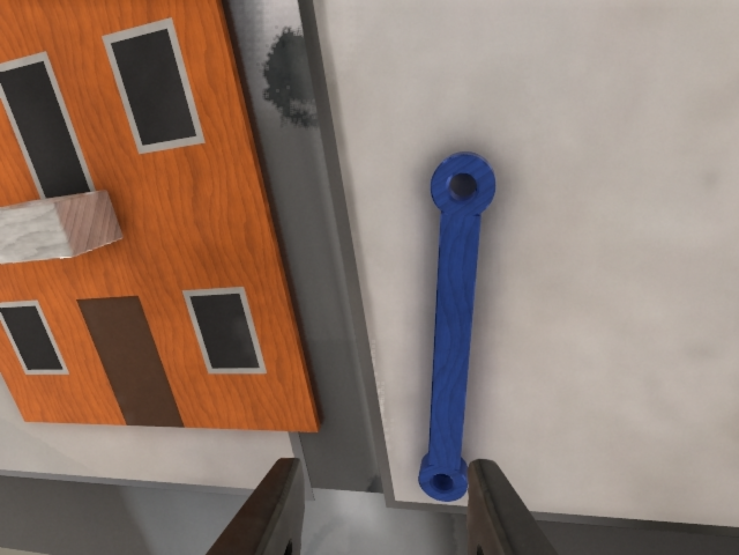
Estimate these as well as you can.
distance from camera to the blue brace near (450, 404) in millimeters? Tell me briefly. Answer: The range from the camera to the blue brace near (450, 404) is 187 millimeters.
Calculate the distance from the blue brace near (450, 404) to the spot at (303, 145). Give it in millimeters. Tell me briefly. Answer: The distance of the blue brace near (450, 404) from the spot at (303, 145) is about 119 millimeters.
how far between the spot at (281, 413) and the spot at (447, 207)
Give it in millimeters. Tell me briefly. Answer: Measured in 3D, the distance from the spot at (281, 413) to the spot at (447, 207) is 129 millimeters.
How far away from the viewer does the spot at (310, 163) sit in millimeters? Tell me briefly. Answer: The depth of the spot at (310, 163) is 176 millimeters.
